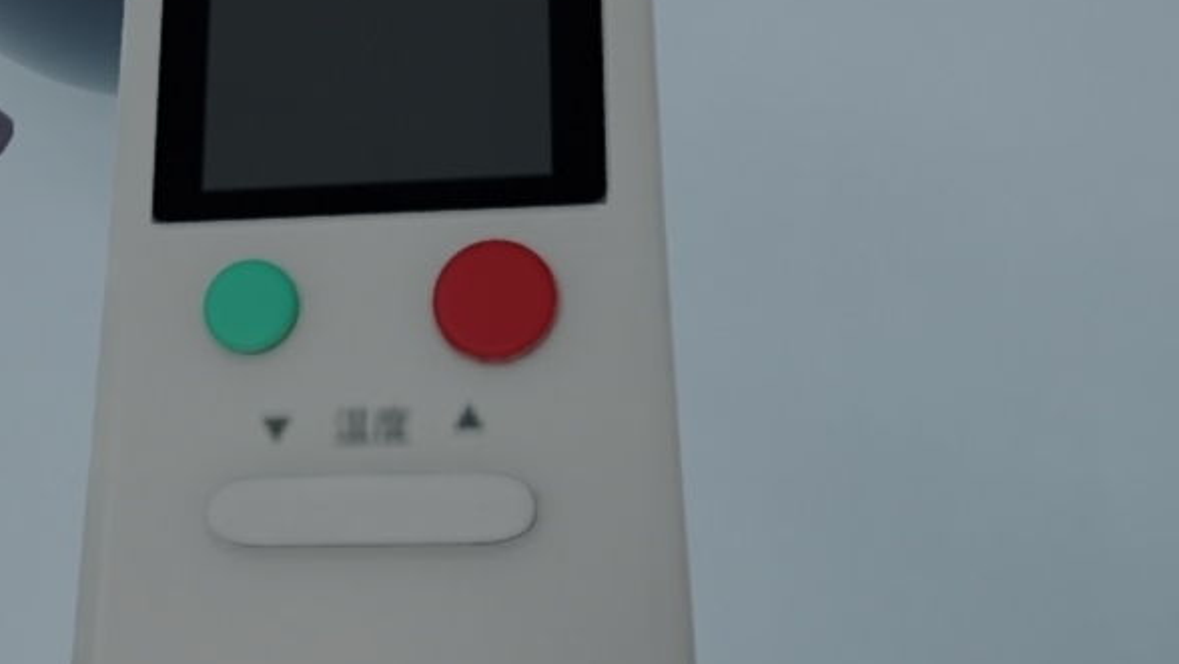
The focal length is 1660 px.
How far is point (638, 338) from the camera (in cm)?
10.6
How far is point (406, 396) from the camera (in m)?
0.108
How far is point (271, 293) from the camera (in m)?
0.110
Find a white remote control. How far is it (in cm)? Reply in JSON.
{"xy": [317, 3], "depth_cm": 11.6}
